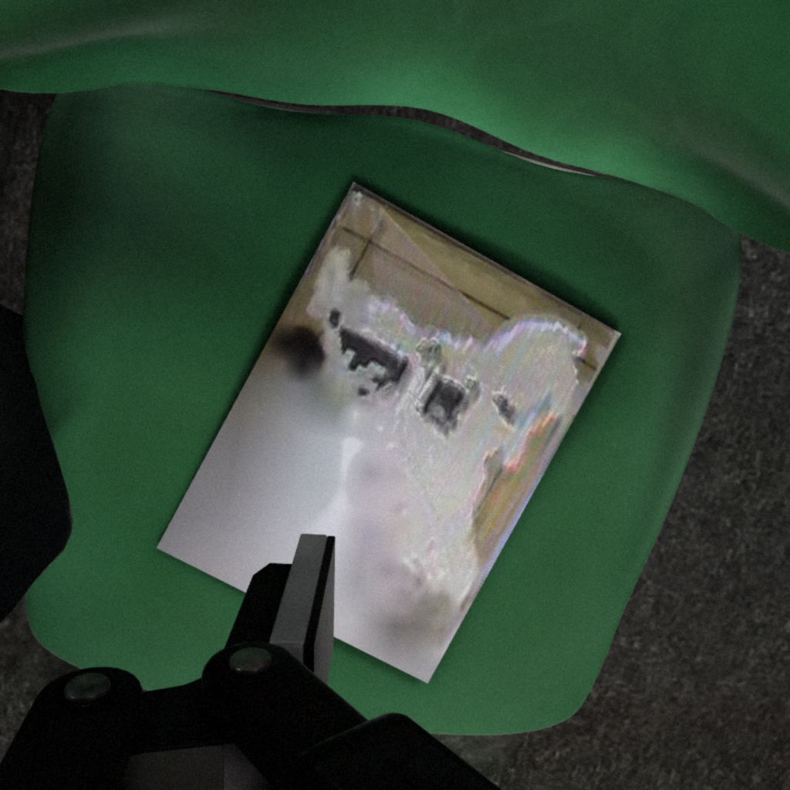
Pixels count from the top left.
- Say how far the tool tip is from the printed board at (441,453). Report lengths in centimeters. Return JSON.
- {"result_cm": 44.4}
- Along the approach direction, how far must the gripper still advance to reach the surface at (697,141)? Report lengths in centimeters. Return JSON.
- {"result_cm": 31.6}
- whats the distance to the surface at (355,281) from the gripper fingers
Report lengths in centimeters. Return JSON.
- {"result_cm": 44.5}
